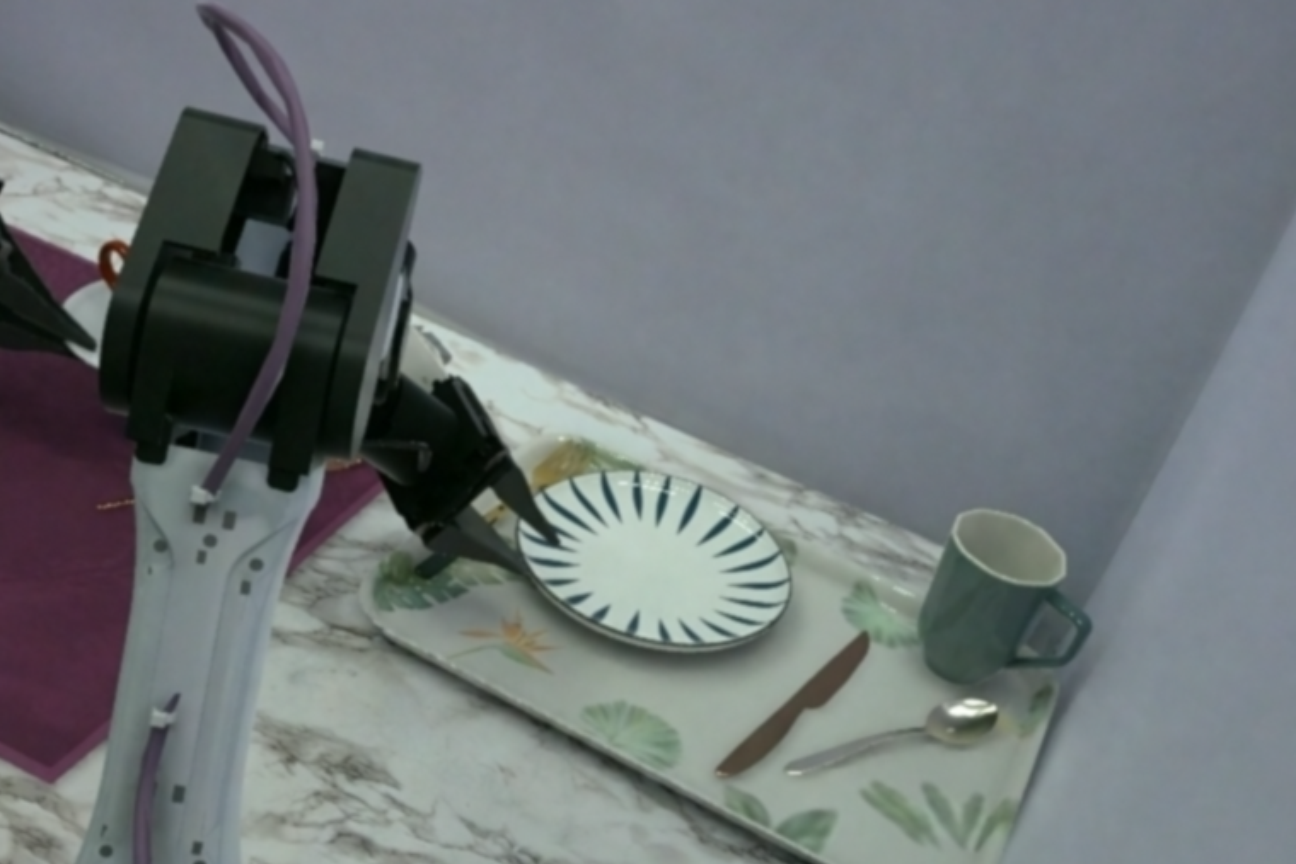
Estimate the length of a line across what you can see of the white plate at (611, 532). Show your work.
Physical size ≈ 20.9 cm
Edges: (515, 525), (790, 594)
Apparent size = √((790 - 515)² + (594 - 525)²) = 284 px
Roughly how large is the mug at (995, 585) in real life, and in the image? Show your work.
Physical size ≈ 11.7 cm
Edges: (980, 509), (1012, 669)
Apparent size = √((1012 - 980)² + (669 - 509)²) = 163 px
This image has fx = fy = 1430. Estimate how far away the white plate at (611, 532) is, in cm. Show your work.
Distance = focal length × physical size / apparent size = 1430 × 20.9 / 284 = 105.2 cm
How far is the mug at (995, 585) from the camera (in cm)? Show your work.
Distance = focal length × physical size / apparent size = 1430 × 11.7 / 163 = 102.6 cm
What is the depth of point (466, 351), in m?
1.270
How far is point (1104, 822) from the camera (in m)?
0.616
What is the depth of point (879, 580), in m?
1.107
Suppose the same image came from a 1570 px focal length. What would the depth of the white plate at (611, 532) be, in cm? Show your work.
Distance = focal length × physical size / apparent size = 1570 × 20.9 / 284 = 115.5 cm
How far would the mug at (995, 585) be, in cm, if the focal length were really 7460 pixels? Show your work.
Distance = focal length × physical size / apparent size = 7460 × 11.7 / 163 = 535.5 cm
